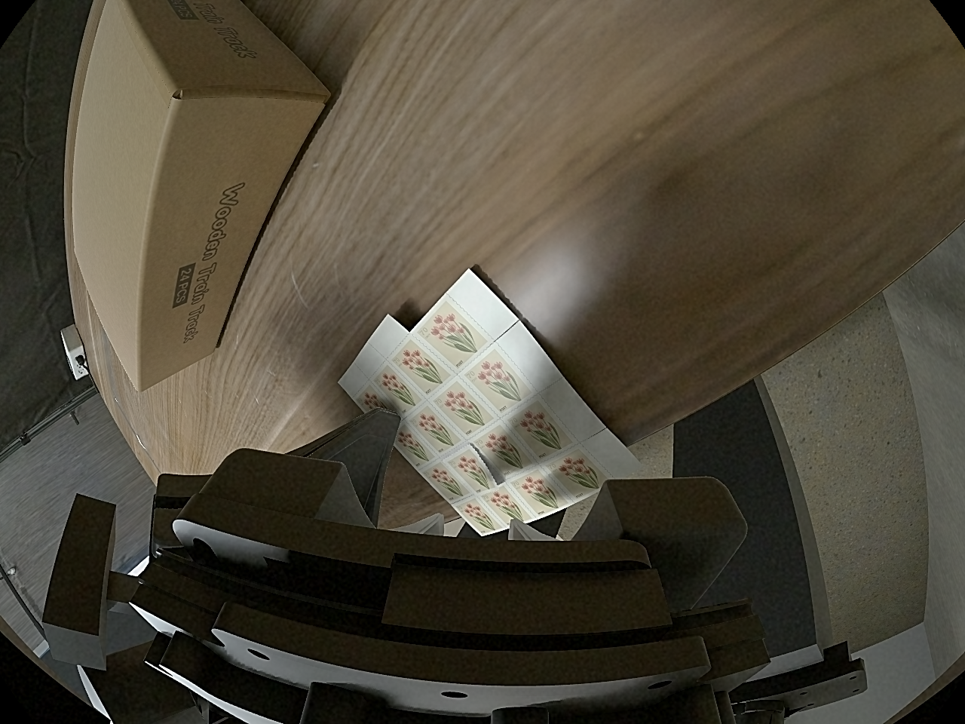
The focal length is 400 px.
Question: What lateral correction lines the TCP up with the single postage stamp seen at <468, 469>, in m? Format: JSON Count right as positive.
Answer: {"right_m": -0.005}

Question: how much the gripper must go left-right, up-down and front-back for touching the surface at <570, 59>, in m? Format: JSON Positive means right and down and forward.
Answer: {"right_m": 0.028, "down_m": -0.169, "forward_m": 0.021}

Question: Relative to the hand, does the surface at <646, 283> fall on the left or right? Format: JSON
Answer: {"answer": "right"}

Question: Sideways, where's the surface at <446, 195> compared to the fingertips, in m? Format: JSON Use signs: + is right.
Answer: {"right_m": -0.012}

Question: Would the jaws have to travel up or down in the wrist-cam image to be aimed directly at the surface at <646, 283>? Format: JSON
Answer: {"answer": "up"}

